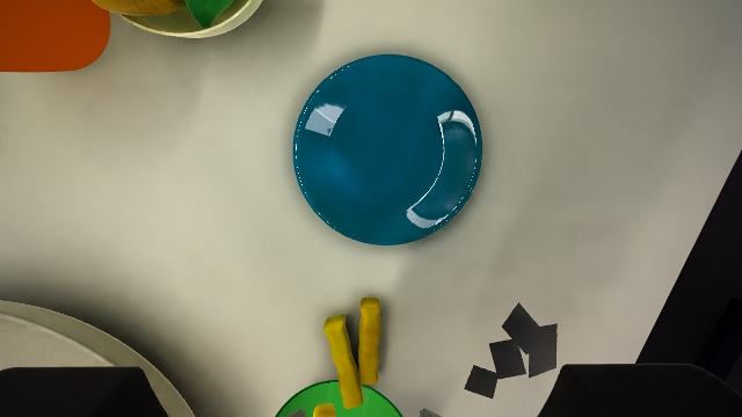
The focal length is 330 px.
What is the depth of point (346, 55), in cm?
17.3
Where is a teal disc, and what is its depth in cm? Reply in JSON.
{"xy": [393, 153], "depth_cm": 18.0}
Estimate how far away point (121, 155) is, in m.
0.18
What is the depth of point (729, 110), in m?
0.18
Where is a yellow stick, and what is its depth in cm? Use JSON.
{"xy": [342, 360], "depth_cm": 18.9}
